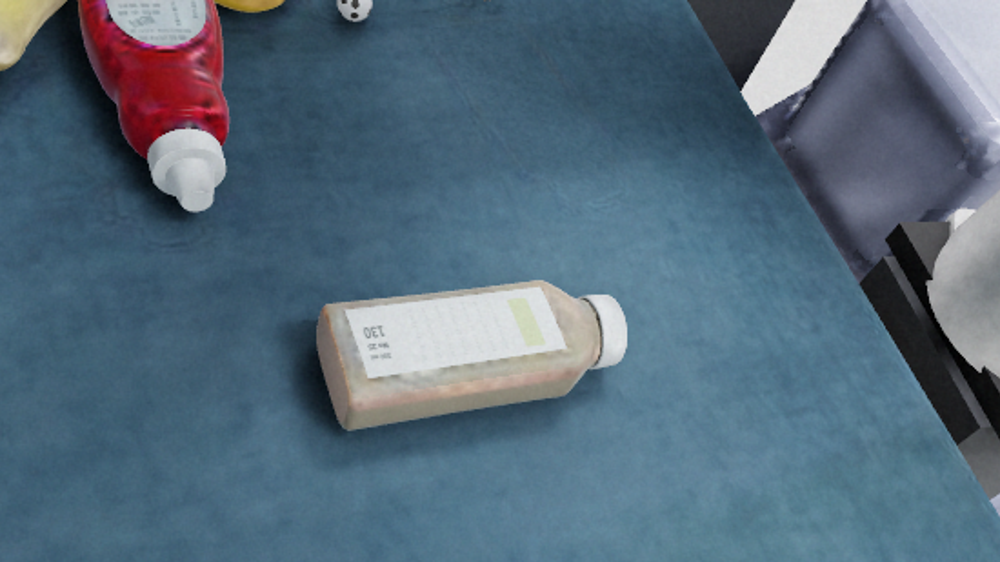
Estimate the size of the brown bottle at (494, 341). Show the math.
Physical size ≈ 15.1 cm
Endpoints: (321, 370), (599, 325)
Size in pixels = √((599 - 321)² + (370 - 325)²) = 282 px
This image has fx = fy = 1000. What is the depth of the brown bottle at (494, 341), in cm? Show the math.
Distance = focal length · physical size / size in pixels = 1000 · 15.1 / 282 = 53.5 cm
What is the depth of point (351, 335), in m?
0.49
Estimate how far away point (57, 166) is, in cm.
54.9
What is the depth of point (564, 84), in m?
0.70
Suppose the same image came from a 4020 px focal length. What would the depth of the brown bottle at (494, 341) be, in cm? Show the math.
Distance = focal length · physical size / size in pixels = 4020 · 15.1 / 282 = 215.3 cm
